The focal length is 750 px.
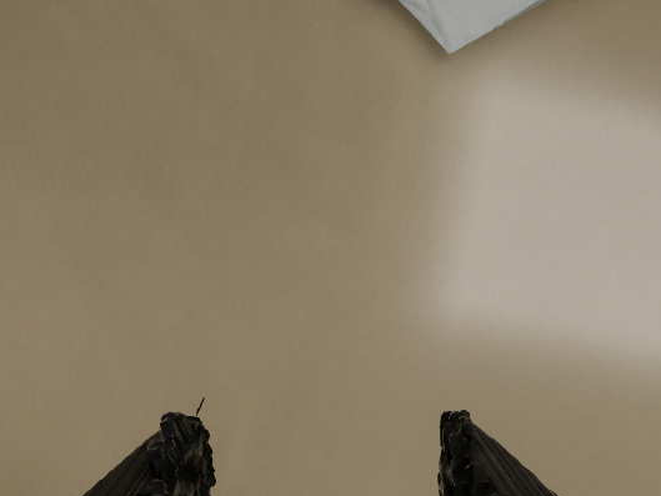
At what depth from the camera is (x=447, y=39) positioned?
199mm

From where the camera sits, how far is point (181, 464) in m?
0.083

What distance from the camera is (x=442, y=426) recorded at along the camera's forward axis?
94 millimetres

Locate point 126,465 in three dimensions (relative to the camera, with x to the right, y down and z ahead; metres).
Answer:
(-0.021, 0.023, 0.078)

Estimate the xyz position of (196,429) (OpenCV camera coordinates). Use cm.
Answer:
(-1.6, 2.2, 9.2)

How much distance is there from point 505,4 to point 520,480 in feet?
0.510

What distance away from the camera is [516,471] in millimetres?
77

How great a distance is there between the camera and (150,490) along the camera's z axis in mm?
73

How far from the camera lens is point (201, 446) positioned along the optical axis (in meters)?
0.092

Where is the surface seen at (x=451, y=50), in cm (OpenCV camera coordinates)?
(3.2, -5.2, 19.9)

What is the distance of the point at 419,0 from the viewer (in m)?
0.200

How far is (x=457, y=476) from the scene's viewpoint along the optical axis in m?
0.085

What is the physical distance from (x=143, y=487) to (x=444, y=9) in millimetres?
161

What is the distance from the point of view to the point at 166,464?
0.253ft
